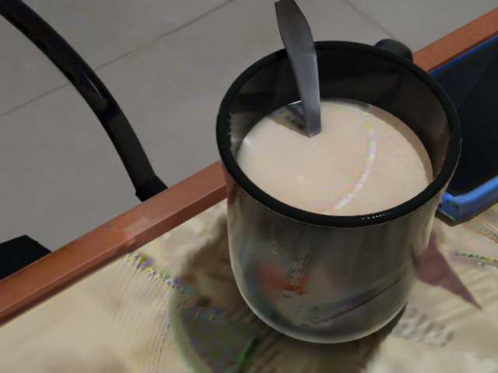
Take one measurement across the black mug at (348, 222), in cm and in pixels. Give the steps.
Actual size ≈ 11.5 cm
Edge pixels: (327, 40), (362, 337)
Size in the image = √((362 - 327)² + (337 - 40)²) = 299 px
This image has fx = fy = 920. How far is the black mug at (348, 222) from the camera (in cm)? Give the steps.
Depth = focal length · actual size / size in the image = 920 · 11.5 / 299 = 35.4 cm
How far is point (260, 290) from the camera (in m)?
0.35
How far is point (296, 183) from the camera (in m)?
0.33
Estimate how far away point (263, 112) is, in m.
0.35
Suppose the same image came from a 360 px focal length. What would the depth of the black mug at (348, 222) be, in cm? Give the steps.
Depth = focal length · actual size / size in the image = 360 · 11.5 / 299 = 13.8 cm
